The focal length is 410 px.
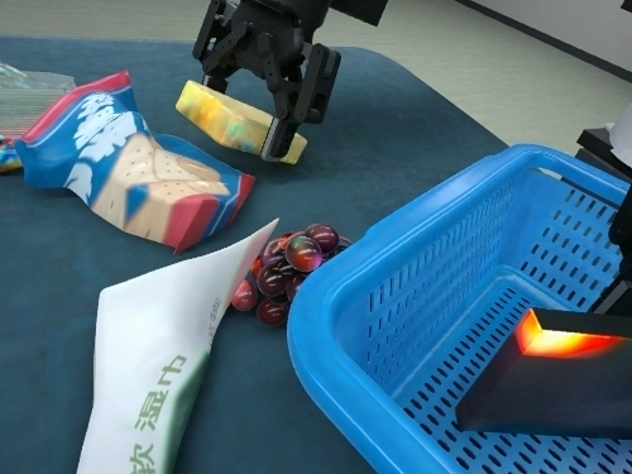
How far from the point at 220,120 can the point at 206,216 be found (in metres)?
0.078

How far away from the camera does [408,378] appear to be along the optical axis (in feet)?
0.815

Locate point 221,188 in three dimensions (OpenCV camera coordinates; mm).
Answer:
(-72, -38, 317)

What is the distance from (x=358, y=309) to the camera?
176 millimetres

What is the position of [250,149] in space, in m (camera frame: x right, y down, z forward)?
(-0.054, -0.074, 0.342)

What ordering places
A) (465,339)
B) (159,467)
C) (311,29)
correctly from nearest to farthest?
(159,467), (465,339), (311,29)

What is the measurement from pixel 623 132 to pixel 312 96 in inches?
17.84

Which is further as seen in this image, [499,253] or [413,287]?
[499,253]

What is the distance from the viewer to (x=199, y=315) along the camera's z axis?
0.781 ft

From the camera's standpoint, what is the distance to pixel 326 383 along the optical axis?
133 mm

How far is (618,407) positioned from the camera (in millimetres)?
209

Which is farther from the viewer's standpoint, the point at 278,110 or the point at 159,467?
the point at 278,110

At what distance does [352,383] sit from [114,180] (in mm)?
236

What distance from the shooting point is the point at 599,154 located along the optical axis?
1.737 ft

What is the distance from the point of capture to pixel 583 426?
0.224 m

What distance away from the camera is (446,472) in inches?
4.65

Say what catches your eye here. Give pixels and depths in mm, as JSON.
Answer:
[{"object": "white packet", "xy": [186, 309], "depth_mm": 230}, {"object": "yellow sponge", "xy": [211, 116], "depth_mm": 319}, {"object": "blue basket", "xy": [480, 210], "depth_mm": 243}]

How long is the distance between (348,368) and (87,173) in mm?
260
